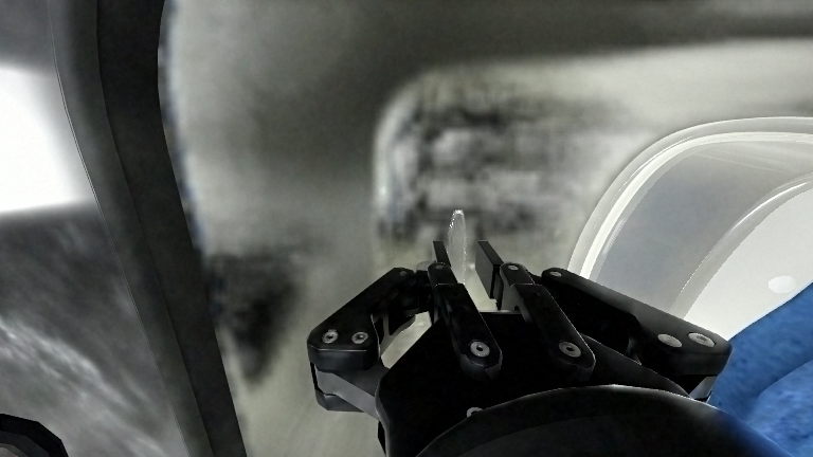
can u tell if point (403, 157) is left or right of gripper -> left
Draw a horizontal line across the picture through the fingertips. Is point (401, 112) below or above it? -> Above
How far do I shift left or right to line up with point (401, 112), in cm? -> 3.9 left
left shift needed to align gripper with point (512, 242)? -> Nope
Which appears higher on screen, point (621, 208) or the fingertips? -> Point (621, 208)
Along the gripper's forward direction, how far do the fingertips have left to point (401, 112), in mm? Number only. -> 9
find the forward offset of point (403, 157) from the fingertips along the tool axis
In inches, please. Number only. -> 0.6
